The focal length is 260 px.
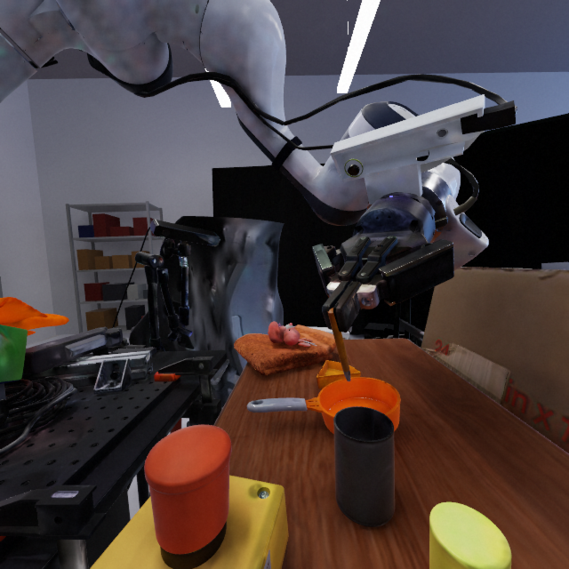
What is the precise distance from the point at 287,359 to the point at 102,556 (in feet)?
1.086

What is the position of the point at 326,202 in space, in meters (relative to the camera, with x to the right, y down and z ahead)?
(0.065, -0.127, 0.402)

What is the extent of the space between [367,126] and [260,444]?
15.05 inches

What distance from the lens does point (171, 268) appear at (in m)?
0.791

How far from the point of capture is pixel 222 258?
84.1cm

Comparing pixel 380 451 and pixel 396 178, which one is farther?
pixel 396 178

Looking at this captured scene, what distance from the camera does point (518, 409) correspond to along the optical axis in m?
0.328

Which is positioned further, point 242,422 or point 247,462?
point 242,422

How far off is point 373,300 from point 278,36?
364 millimetres

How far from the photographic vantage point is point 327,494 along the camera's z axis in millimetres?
205

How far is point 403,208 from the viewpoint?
246mm

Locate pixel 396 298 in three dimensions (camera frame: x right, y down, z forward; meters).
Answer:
(0.086, 0.011, 0.202)

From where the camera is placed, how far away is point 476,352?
16.29 inches

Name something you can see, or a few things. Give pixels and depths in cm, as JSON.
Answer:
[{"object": "thin orange-brown stick", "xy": [341, 354], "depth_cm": 20.2}, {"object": "dark gray cylindrical container", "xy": [365, 448], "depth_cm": 17.3}, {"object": "pink plush toy", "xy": [292, 337], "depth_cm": 49.1}]

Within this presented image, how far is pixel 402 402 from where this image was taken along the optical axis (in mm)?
332

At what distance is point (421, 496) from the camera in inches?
7.87

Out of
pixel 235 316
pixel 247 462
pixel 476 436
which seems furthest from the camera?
pixel 235 316

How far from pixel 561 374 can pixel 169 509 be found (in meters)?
0.393
